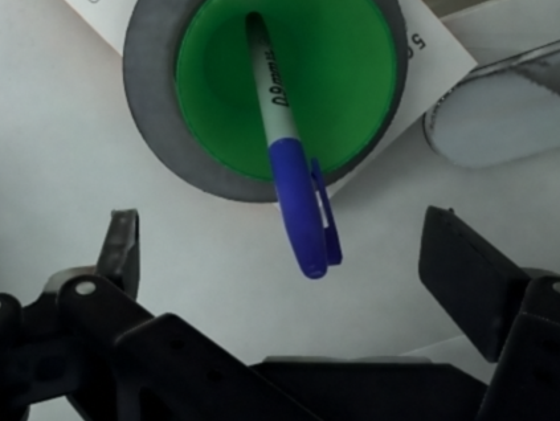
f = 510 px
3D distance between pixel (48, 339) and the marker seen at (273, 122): 11.8 cm
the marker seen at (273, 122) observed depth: 19.2 cm
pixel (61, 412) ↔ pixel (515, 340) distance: 33.2 cm
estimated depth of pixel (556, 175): 36.0 cm
